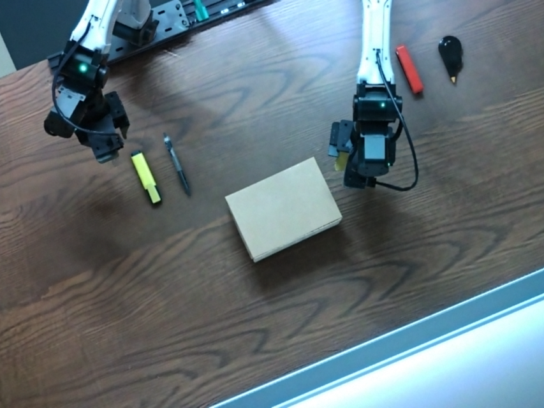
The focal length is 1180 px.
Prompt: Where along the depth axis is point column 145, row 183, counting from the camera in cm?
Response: Roughly 245 cm.

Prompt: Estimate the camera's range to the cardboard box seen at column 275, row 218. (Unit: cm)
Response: Roughly 235 cm.

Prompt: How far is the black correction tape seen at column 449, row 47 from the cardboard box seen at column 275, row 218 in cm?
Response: Roughly 53 cm.

